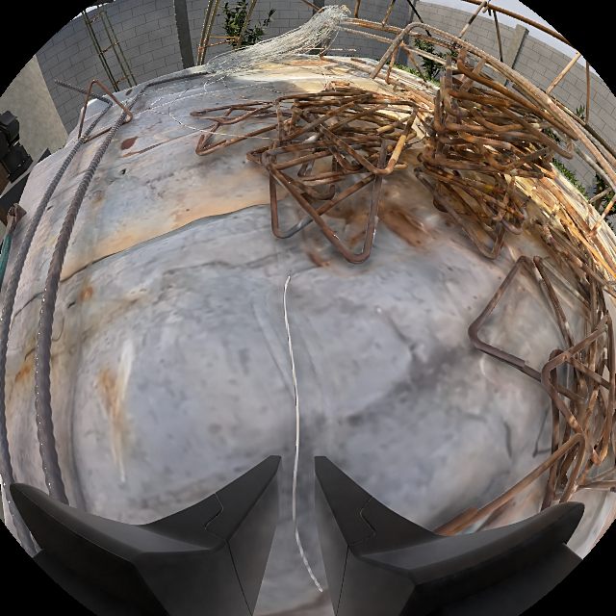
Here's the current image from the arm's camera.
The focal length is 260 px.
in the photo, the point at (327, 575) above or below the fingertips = Below
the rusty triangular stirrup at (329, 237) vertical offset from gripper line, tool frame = Up by 0.107 m
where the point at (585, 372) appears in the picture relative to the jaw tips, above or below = Above
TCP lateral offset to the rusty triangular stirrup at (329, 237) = Right by 0.018 m
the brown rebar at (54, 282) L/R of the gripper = Left
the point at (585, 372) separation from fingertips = 0.199 m
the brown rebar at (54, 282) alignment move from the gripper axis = Left by 0.173 m, up by 0.076 m
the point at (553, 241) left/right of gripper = Right
